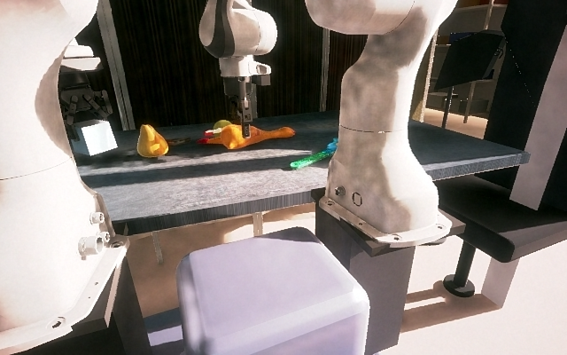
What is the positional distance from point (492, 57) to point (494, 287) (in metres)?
0.895

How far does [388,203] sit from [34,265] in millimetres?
424

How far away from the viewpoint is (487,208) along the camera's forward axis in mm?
1043

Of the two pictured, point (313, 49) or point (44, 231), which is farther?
point (313, 49)

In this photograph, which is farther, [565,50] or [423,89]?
[423,89]

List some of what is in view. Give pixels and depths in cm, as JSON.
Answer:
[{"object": "green handled toy", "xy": [330, 146], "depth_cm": 82.6}, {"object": "orange rubber chicken", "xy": [233, 138], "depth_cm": 84.2}, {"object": "white cube", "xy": [94, 129], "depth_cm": 71.9}, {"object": "yellow pear", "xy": [149, 145], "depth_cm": 79.2}]

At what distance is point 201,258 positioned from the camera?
0.394 metres

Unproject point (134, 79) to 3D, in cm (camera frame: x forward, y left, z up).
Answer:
(116.4, 57.3, 37.6)

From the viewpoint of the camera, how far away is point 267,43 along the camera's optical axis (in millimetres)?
703

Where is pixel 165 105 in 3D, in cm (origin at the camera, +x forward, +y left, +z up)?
(123.4, 48.1, 29.4)

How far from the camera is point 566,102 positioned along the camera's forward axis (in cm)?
90.0

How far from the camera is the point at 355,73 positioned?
45.9 cm

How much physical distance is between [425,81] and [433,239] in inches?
77.81

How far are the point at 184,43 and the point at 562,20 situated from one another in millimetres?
1269

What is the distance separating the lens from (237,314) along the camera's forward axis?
12.22 inches

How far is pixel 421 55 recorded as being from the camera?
0.445m

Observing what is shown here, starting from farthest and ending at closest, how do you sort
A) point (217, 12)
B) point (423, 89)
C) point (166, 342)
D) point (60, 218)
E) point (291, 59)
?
point (423, 89)
point (291, 59)
point (166, 342)
point (217, 12)
point (60, 218)

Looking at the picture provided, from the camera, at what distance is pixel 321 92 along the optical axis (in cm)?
158.0
